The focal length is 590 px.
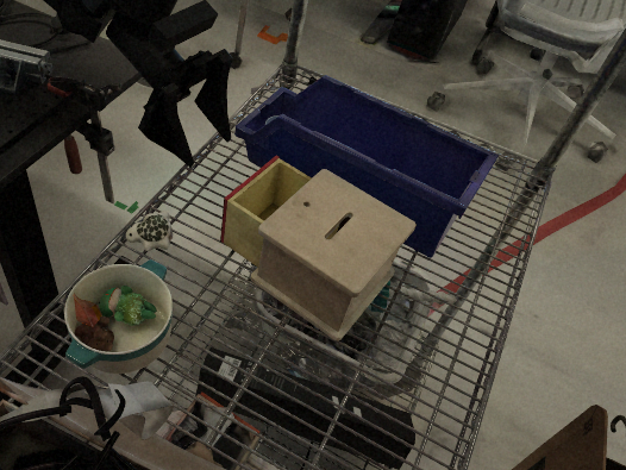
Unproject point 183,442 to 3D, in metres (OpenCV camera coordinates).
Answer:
(-0.220, 0.352, 0.998)

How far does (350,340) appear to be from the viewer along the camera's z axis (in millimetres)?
1320

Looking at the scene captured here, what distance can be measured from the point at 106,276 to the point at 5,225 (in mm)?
372

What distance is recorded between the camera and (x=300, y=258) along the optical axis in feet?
2.352

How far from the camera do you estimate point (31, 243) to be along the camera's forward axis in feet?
3.500

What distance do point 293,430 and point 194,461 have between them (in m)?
0.719

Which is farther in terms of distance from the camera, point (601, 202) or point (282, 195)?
point (601, 202)

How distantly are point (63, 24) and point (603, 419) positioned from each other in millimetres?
1051

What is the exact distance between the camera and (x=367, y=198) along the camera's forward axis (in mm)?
799

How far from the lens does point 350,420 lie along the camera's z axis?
1.205 metres

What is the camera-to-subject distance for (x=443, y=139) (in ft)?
2.901

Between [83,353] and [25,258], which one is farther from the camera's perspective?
[25,258]

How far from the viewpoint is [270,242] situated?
28.86 inches

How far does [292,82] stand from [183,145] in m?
0.457

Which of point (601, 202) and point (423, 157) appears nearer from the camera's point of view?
point (423, 157)

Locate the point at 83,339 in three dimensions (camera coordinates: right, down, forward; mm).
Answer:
(-271, 124, 682)

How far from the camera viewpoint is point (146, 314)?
0.720 metres
